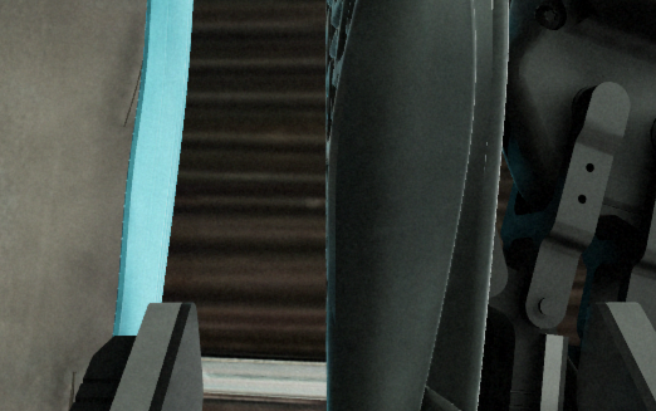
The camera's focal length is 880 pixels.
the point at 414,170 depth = 16 cm
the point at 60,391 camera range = 37 cm
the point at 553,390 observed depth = 24 cm
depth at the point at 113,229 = 39 cm
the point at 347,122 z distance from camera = 15 cm
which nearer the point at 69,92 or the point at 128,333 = the point at 128,333
